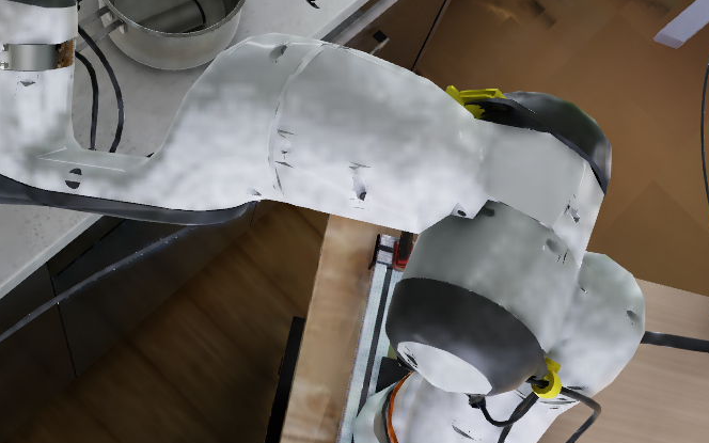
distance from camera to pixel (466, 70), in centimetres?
Looks like 247 cm.
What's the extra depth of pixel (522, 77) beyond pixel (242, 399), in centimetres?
Depth difference is 33 cm.
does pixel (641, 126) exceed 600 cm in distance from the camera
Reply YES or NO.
NO
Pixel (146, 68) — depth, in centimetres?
The depth is 134 cm.
